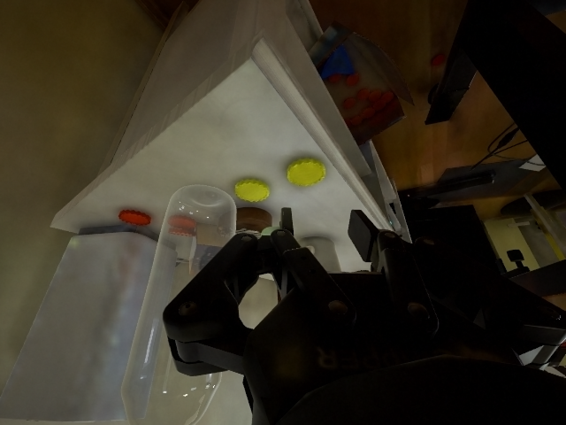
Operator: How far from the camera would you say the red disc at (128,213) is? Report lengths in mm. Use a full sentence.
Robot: From where the picture was taken, the red disc at (128,213) is about 243 mm away.
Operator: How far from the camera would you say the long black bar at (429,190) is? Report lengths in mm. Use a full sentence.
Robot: From where the picture was taken, the long black bar at (429,190) is about 1288 mm away.
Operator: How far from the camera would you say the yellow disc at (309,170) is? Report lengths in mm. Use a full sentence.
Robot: From where the picture was taken, the yellow disc at (309,170) is about 179 mm away.
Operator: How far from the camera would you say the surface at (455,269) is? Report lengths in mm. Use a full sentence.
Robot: From where the picture was taken, the surface at (455,269) is about 101 mm away.
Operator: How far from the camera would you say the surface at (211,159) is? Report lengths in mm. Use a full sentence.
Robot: From where the picture was taken, the surface at (211,159) is about 174 mm away.
